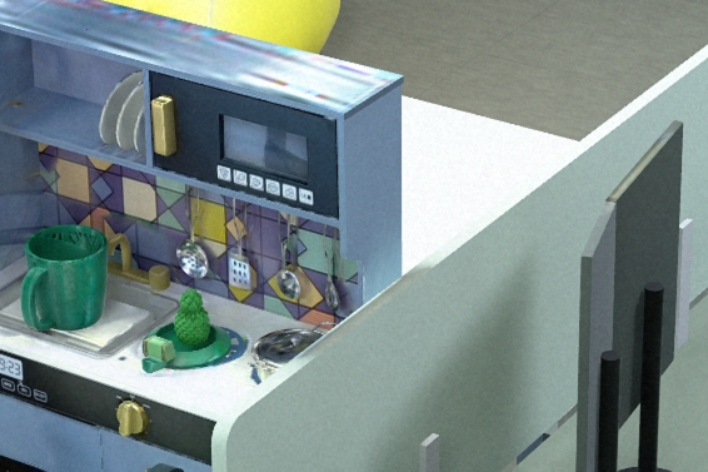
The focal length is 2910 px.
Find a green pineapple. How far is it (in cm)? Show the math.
Position in the image: (190, 317)
Edges: (192, 289), (192, 345)
Span in pixels = 345 - 289 = 56 px
True span ~ 6.8 cm
Distance from the camera = focal length * true span / span in pixels = 2910 * 6.8 / 56 = 353.4 cm
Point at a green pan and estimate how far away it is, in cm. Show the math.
Position in the image: (217, 348)
Edges: (142, 349), (231, 342)
Span in pixels = sqrt((231 - 142)**2 + (349 - 342)**2) = 89 px
True span ~ 10.9 cm
Distance from the camera = focal length * true span / span in pixels = 2910 * 10.9 / 89 = 356.4 cm
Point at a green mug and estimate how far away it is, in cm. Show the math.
Position in the image: (65, 277)
Edges: (63, 225), (63, 330)
Span in pixels = 330 - 225 = 105 px
True span ~ 12.8 cm
Distance from the camera = focal length * true span / span in pixels = 2910 * 12.8 / 105 = 354.7 cm
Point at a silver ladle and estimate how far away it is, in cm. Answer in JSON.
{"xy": [293, 283], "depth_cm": 343.2}
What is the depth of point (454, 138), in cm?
457.6
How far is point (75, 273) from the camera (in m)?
3.410
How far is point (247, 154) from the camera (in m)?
3.271
